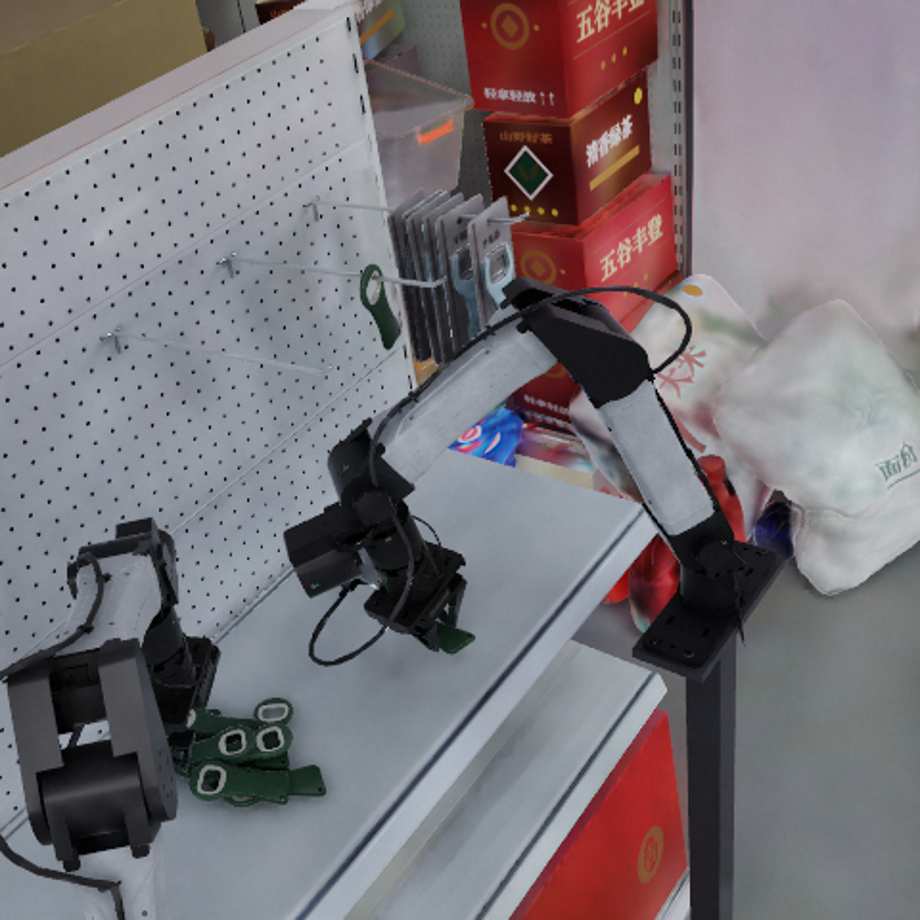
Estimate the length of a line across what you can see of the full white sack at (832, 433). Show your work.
True size: about 54.0 cm
Edge pixels: (774, 335), (902, 551)
Size in the image = sqrt((902 - 774)^2 + (551 - 335)^2) = 251 px
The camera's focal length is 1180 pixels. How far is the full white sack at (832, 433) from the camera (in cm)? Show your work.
Depth = focal length * true size / size in the image = 1180 * 54.0 / 251 = 253.9 cm
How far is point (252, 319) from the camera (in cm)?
137.1
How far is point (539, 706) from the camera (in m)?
1.649
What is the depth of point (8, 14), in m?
1.831
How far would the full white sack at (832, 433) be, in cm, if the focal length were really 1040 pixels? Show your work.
Depth = focal length * true size / size in the image = 1040 * 54.0 / 251 = 223.7 cm
